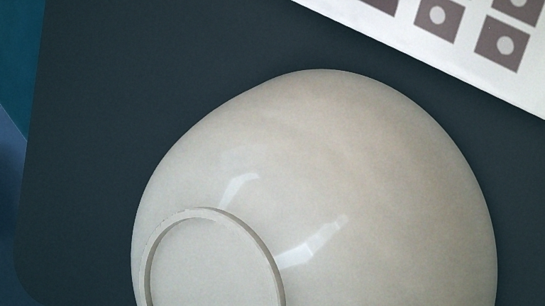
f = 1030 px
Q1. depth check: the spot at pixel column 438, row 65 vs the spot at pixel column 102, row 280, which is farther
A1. The spot at pixel column 102, row 280.

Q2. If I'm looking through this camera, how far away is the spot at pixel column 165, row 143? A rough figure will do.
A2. 37 cm.

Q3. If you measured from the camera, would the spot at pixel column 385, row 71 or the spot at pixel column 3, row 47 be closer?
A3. The spot at pixel column 385, row 71.

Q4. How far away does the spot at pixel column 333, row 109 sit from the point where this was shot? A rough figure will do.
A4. 30 cm.

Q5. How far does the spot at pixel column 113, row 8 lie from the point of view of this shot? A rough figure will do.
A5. 38 cm.

